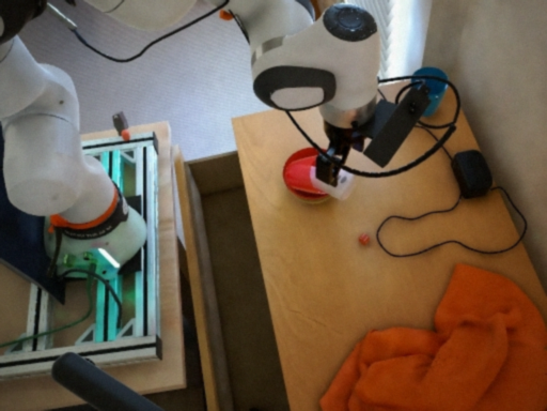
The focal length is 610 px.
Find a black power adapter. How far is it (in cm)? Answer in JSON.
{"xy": [469, 167], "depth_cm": 118.3}
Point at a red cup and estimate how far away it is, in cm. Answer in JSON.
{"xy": [303, 182], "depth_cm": 115.2}
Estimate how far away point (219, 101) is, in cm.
238.3
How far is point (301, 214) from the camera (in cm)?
121.0
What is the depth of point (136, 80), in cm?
247.7
